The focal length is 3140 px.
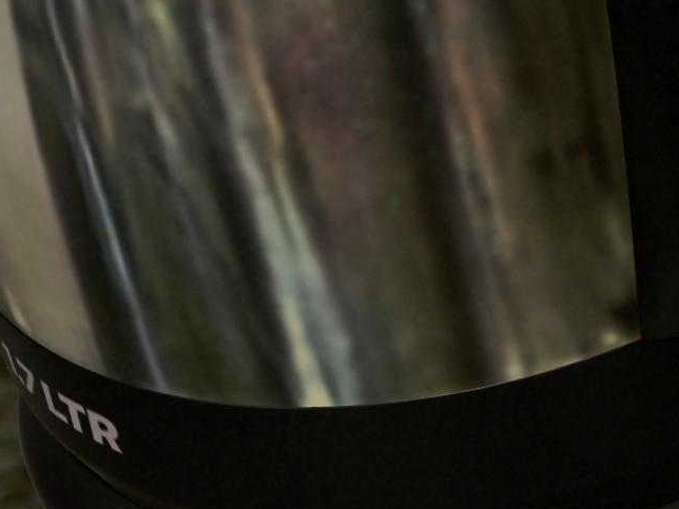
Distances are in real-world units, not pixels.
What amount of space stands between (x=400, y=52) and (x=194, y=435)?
2.97 inches

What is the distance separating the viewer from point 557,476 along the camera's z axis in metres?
0.441

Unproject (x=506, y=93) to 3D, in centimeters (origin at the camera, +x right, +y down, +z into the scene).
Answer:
(2.1, -2.1, 40.5)

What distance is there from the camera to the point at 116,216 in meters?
0.427

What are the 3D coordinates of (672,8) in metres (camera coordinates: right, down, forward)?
(0.042, -0.031, 0.399)

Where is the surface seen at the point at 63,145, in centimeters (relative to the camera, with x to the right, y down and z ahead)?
(-3.7, -1.5, 42.5)

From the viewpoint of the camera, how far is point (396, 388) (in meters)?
0.430

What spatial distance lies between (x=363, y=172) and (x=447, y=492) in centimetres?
5.6

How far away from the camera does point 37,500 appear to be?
1.685ft

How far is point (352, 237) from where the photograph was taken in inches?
16.37

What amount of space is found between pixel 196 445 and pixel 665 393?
6.7 cm

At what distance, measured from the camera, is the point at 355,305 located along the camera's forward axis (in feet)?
1.385

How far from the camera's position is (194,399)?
0.442 metres

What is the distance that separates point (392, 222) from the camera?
0.414 meters

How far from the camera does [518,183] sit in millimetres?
412
